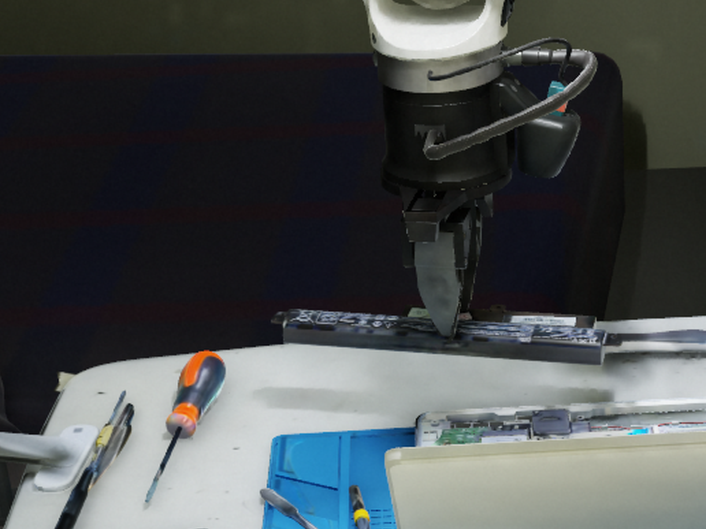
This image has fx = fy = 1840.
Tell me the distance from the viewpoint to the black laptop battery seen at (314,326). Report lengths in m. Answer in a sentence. From the lens, the black laptop battery seen at (314,326) is about 1.18 metres away.
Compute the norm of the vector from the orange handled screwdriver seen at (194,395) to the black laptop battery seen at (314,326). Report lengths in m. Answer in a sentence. The segment joining the orange handled screwdriver seen at (194,395) and the black laptop battery seen at (314,326) has a length of 0.10 metres.
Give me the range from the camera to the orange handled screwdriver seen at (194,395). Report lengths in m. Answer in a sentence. From the viewpoint of this photo, the orange handled screwdriver seen at (194,395) is 1.21 metres away.
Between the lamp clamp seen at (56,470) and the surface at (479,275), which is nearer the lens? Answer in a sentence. Of the surface at (479,275) and the lamp clamp seen at (56,470), the shallower in depth is the lamp clamp seen at (56,470).
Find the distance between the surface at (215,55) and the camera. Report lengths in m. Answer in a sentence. From where the picture was taken, the surface at (215,55) is about 2.53 metres away.
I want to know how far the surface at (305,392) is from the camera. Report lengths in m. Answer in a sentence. From the lens, the surface at (305,392) is about 1.24 metres away.
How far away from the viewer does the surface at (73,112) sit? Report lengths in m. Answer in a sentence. The surface at (73,112) is at a depth of 2.38 metres.
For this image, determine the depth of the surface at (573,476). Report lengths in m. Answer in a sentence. The distance from the camera to the surface at (573,476) is 0.84 metres.
